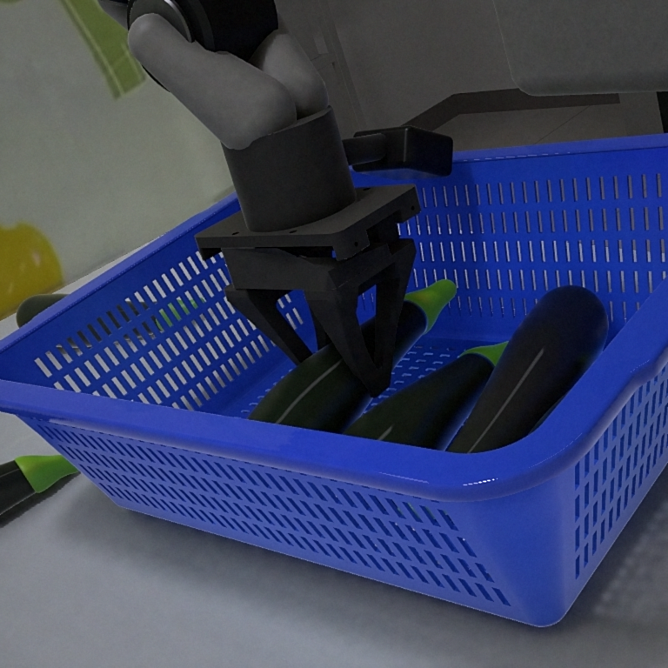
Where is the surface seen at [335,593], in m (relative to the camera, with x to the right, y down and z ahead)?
(0.001, 0.115, 0.441)

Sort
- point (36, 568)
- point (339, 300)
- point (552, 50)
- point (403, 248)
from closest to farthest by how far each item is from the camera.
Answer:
point (339, 300), point (403, 248), point (36, 568), point (552, 50)

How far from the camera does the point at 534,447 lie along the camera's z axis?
297 mm

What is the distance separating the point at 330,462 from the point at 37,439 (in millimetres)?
415

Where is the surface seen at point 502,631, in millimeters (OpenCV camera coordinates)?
(66, 116, 389)

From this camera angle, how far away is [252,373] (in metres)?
0.635

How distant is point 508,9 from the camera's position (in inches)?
27.26

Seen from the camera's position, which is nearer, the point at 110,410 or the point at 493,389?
the point at 110,410

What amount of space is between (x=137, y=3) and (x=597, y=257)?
0.870ft

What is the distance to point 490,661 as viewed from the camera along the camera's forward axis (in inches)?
14.83

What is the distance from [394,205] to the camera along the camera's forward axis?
1.540ft

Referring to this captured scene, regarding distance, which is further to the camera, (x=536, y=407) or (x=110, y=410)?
(x=536, y=407)

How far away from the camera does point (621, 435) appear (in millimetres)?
367

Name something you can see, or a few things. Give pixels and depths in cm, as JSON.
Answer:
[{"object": "blue plastic basket", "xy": [597, 456], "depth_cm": 35.2}]

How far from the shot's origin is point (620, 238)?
518mm

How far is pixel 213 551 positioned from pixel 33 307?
0.387 m

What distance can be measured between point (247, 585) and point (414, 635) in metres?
0.097

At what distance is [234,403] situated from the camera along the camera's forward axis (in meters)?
0.622
